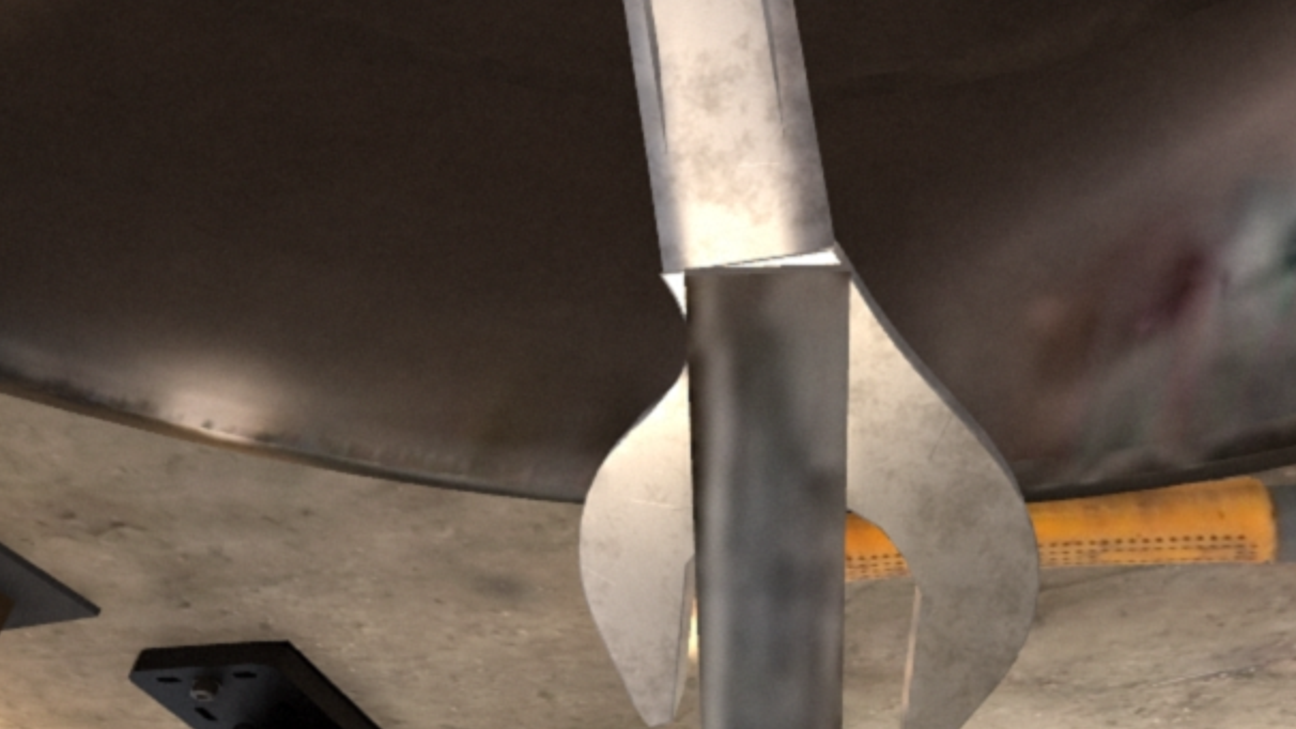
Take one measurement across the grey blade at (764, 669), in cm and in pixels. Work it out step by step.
Real size ≈ 1.1 cm
Endpoints: (699, 669), (842, 669)
Apparent size = 842 - 699 = 143 px
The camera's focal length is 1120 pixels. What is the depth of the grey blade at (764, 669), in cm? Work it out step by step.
Depth = focal length × real size / apparent size = 1120 × 1.1 / 143 = 8.6 cm
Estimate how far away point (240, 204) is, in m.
0.151
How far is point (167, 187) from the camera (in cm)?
14.8
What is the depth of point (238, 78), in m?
0.164
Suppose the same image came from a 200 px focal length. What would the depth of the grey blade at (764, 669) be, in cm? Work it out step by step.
Depth = focal length × real size / apparent size = 200 × 1.1 / 143 = 1.5 cm
